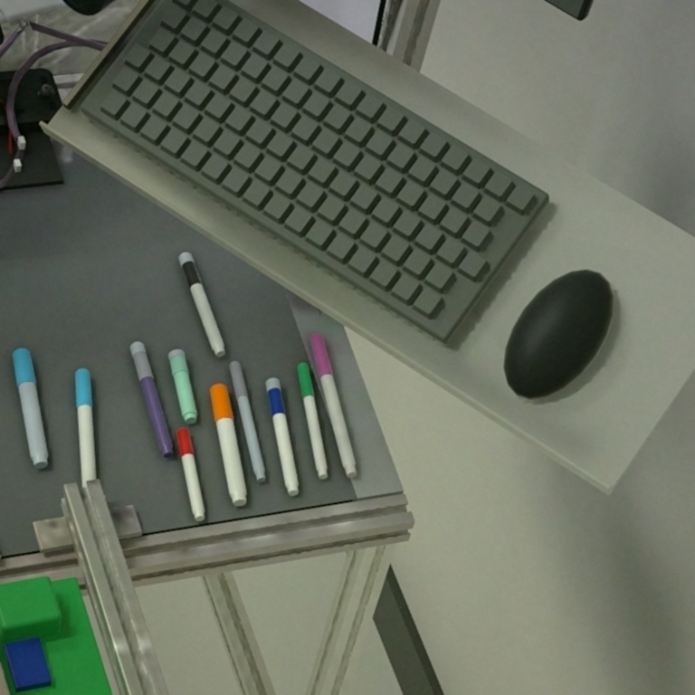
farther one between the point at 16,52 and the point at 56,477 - The point at 16,52.
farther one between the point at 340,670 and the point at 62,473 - The point at 340,670.
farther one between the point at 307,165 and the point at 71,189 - The point at 71,189.
